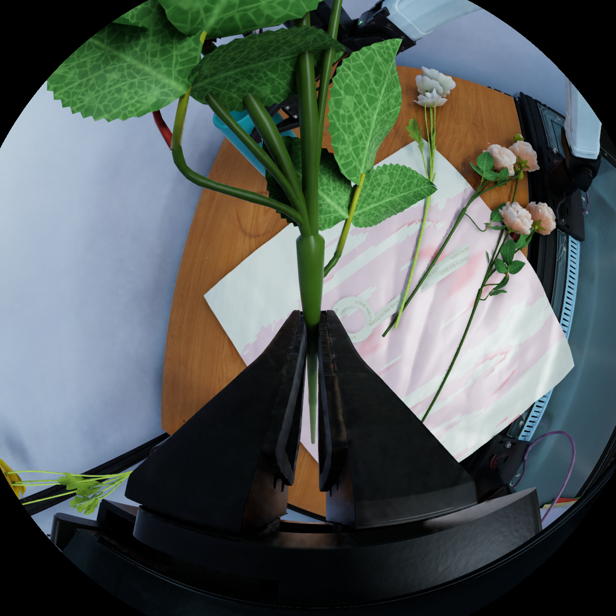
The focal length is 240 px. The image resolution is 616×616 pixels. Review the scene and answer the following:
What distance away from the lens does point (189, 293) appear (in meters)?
0.493

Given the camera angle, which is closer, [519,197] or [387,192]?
[387,192]

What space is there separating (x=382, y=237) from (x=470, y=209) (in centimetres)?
17.8

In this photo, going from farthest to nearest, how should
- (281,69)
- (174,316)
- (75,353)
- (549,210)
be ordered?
(174,316), (75,353), (549,210), (281,69)

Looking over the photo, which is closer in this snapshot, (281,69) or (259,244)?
(281,69)

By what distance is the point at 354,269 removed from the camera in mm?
385

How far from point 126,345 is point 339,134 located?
569 mm

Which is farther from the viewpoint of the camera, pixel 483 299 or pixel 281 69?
pixel 483 299

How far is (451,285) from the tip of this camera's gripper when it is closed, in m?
0.337

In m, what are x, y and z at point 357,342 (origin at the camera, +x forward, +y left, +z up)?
(0.384, -0.082, -0.056)

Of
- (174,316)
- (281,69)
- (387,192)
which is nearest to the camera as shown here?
(281,69)

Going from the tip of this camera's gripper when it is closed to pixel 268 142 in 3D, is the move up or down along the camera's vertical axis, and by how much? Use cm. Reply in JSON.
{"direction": "up", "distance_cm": 4.1}

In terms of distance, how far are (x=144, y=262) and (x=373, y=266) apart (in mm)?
458

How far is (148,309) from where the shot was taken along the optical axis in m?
0.465

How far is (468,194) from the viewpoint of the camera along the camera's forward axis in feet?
1.067

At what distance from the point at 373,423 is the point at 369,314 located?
1.142ft

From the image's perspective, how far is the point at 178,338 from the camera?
0.505 meters

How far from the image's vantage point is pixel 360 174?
0.188 feet

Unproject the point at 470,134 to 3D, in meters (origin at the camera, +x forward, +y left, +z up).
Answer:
(0.316, -0.332, 0.353)

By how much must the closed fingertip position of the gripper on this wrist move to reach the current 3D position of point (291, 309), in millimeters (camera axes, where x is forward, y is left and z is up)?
(314, 30, 4)

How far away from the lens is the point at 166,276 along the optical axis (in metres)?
0.495

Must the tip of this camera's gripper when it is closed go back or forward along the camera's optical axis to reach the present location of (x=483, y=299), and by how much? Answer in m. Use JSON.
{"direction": "forward", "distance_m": 0.227}

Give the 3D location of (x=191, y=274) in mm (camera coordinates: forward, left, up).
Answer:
(492, 263, 76)

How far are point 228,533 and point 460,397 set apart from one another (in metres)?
0.418

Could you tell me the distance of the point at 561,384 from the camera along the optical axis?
0.877 ft

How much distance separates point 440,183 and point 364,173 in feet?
1.313

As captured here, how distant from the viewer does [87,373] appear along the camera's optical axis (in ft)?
1.059
